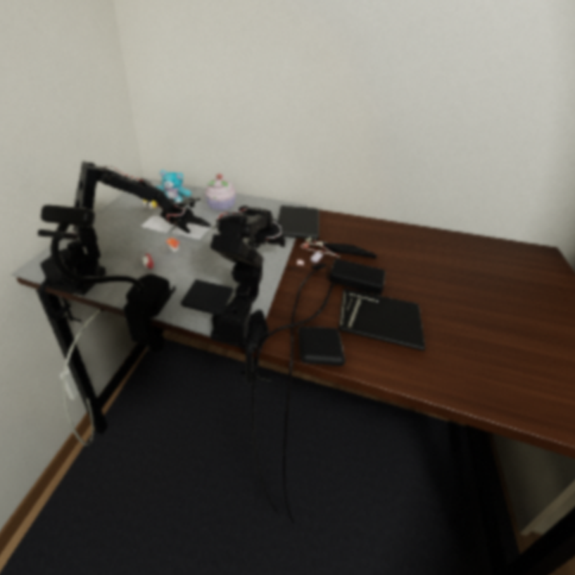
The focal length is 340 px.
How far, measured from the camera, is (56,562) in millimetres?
996

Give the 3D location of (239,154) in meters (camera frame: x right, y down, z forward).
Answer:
(-0.167, -0.439, 0.996)

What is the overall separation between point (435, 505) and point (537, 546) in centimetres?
38.1

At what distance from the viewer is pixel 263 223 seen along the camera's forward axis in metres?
0.615

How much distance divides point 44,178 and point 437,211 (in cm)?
104.1

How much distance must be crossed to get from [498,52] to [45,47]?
3.320 ft

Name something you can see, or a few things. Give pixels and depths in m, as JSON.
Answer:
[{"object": "black rounded square case", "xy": [316, 353], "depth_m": 0.639}]

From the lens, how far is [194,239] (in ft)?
2.860

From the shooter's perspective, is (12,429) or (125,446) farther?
(125,446)

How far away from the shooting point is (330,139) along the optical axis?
91.0 centimetres

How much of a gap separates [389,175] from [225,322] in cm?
63.9

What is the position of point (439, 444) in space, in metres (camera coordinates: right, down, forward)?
(0.453, 0.454, 1.370)

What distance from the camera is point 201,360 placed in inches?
58.03

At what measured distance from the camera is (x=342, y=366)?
2.136ft

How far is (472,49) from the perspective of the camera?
0.720 metres

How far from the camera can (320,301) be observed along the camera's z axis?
0.758 meters

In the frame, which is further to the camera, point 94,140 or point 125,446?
point 125,446

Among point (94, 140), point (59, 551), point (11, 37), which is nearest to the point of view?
point (11, 37)
